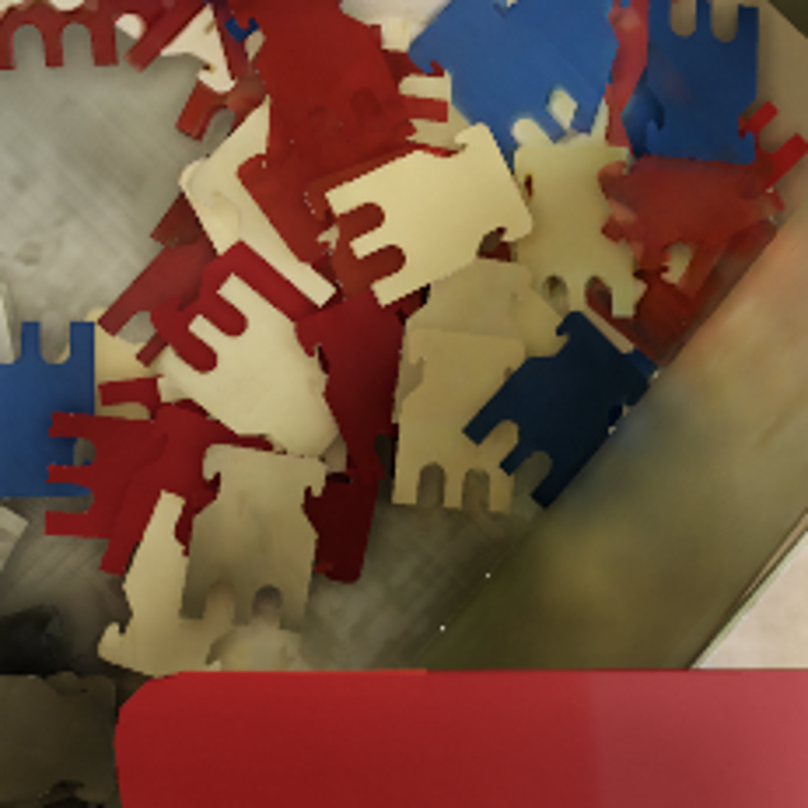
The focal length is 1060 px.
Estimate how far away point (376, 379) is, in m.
0.482
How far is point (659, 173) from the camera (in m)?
0.500
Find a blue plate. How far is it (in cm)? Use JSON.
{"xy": [15, 463], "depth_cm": 46.8}
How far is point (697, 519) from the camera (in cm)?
25.8
